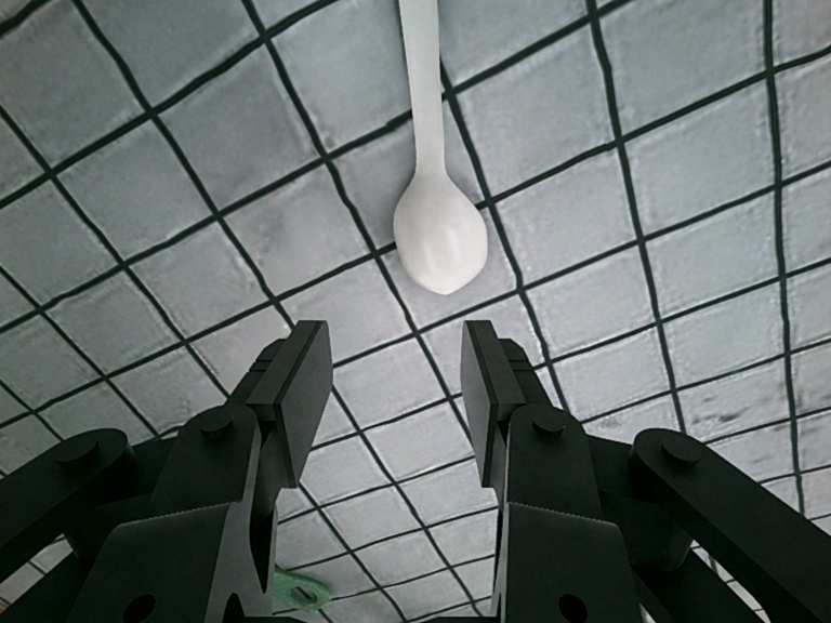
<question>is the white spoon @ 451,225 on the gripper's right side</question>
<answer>Yes.</answer>
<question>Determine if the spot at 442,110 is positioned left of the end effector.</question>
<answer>No.</answer>
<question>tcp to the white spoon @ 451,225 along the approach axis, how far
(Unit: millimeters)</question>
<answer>The white spoon @ 451,225 is 48 millimeters ahead.</answer>
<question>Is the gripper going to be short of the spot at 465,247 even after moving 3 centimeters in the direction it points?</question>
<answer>Yes.</answer>
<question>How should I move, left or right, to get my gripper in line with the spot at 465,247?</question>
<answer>Easy: right.</answer>
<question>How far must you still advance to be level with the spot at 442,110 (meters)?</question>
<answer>About 0.058 meters, forward only.</answer>
